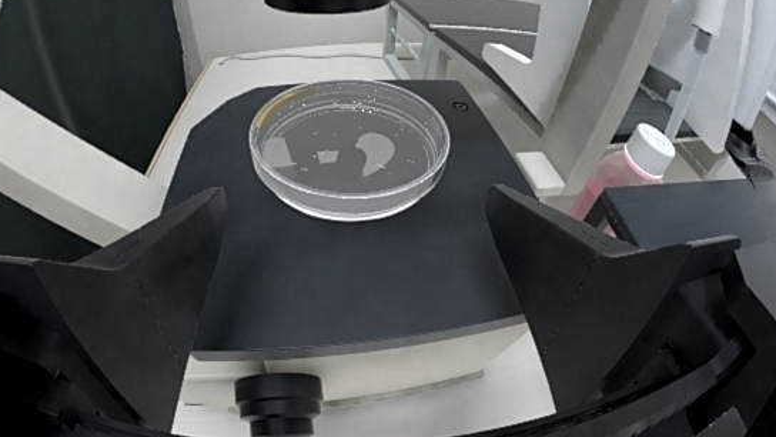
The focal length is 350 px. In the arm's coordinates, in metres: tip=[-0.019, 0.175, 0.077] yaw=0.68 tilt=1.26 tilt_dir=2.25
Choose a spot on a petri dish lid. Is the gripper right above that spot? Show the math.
Petri dish lid: pixel (334, 142)
Where the gripper would land: (355, 252)
Gap right in the image ≈ -0.008 m
Gap up in the image ≈ 0.045 m
Image right, in the arm's axes = (cos(yaw), sin(yaw)) = (cos(0.68), sin(0.68)) = (0.778, 0.629)
Image up, in the arm's axes = (-sin(yaw), cos(yaw)) = (-0.629, 0.778)
Move = gap right × image right + gap up × image up = -0.008 × (0.778, 0.629) + 0.045 × (-0.629, 0.778) = (-0.035, 0.030) m
New position = tip + move = (-0.019, 0.175) + (-0.035, 0.030) = (-0.054, 0.205) m
Distance to move = √((-0.035)² + 0.030²) = 0.046 m
Lined up (within 0.02 m)? 0.046 ≥ 0.02, so no
